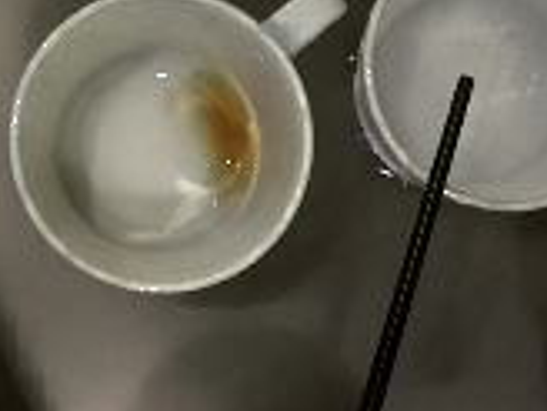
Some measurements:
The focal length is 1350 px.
| distance camera to pixel (271, 41) | 406 mm. |
| the white cup at (151, 142) distance from lens | 465 mm. |
| pixel (95, 168) z distance from camera | 462 mm. |
| distance camera to pixel (281, 111) | 429 mm. |
| pixel (281, 111) → the white cup at (151, 142) length | 57 mm. |
| pixel (121, 115) distance from pixel (95, 168) | 20 mm. |
